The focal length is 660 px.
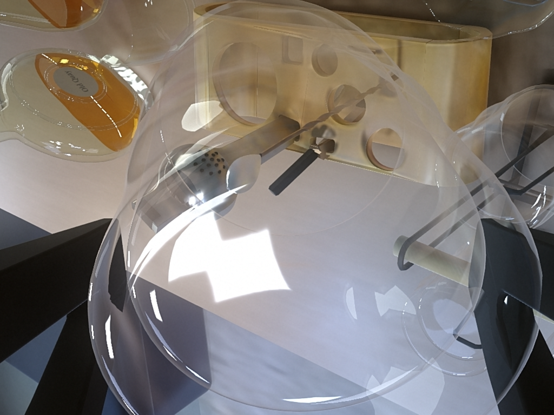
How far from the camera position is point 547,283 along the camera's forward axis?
0.09 meters

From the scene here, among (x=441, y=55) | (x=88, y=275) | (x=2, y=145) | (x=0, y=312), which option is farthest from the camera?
(x=2, y=145)

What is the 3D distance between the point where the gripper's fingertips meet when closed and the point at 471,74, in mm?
360

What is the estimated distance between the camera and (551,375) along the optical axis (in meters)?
0.10

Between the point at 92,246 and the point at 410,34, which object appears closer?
the point at 92,246

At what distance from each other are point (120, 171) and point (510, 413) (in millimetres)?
811

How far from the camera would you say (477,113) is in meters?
0.46

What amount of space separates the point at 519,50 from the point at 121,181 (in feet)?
1.84

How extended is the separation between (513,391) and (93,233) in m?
0.07

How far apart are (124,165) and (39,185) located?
0.25m

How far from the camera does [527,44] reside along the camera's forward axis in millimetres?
467

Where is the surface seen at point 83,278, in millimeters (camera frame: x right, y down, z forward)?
(-27, 10, 93)

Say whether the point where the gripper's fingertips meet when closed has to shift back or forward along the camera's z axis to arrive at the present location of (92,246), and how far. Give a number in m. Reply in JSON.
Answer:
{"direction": "back", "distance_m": 0.020}

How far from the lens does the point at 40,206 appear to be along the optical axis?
1059mm

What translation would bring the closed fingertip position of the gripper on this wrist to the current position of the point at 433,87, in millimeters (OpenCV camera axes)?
(102, -90, 329)

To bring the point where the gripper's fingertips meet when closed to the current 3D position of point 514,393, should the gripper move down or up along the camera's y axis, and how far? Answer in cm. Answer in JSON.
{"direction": "down", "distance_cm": 2.0}

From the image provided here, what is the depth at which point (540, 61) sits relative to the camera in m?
0.47

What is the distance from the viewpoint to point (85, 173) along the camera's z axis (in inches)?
36.64

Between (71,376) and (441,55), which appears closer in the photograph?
(71,376)

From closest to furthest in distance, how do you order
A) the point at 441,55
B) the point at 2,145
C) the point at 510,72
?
the point at 441,55 → the point at 510,72 → the point at 2,145

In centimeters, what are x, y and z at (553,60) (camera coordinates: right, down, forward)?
(19.4, -10.3, 46.0)

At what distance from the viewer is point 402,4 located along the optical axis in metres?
0.52

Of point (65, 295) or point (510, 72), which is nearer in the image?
point (65, 295)

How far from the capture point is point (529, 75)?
1.555 ft

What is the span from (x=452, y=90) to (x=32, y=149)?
29.58 inches

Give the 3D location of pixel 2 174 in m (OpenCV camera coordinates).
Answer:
(-0.465, -0.055, 1.111)

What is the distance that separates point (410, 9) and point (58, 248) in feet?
1.58
